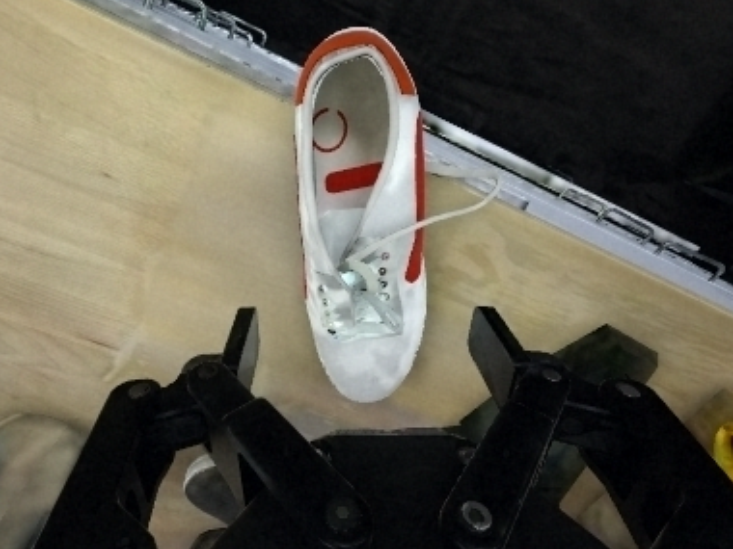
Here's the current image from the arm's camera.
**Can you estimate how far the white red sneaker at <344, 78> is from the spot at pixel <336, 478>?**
0.204 m

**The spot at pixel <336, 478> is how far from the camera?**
0.083 m

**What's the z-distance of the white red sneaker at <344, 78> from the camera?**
0.220 m

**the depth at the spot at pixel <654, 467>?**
0.103 m

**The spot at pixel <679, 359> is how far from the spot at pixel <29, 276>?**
0.503 m

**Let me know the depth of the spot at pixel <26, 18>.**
0.202 m

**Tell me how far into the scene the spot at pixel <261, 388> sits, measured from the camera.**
0.329 m

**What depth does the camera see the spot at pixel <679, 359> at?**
0.346 m

